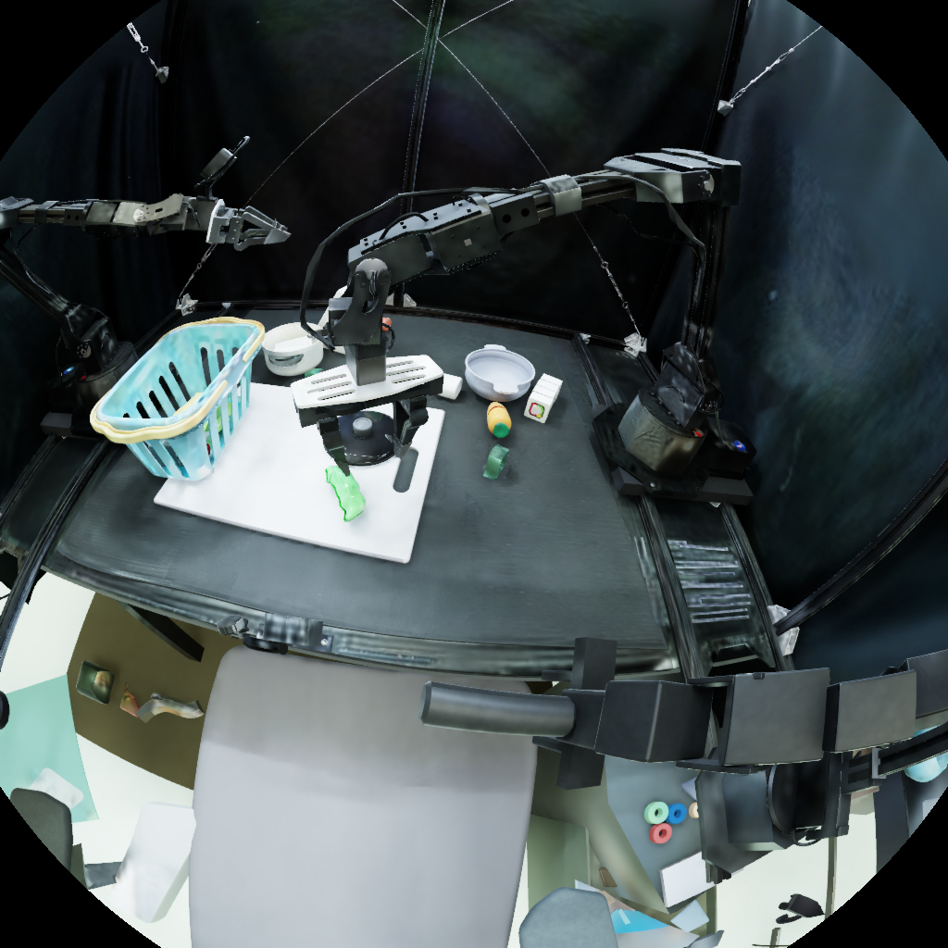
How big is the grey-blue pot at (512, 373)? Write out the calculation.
Real span ≈ 12.0 cm
Edges: (466, 358), (527, 390)
Span in pixels = sqrt((527 - 466)^2 + (390 - 358)^2) = 69 px
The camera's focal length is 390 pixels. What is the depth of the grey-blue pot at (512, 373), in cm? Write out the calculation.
Distance from the camera = focal length * real span / span in pixels = 390 * 12.0 / 69 = 67.8 cm
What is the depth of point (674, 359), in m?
0.483
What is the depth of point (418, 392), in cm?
38.6
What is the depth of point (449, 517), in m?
0.475
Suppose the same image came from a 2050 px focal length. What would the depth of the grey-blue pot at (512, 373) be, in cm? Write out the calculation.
Distance from the camera = focal length * real span / span in pixels = 2050 * 12.0 / 69 = 356.5 cm
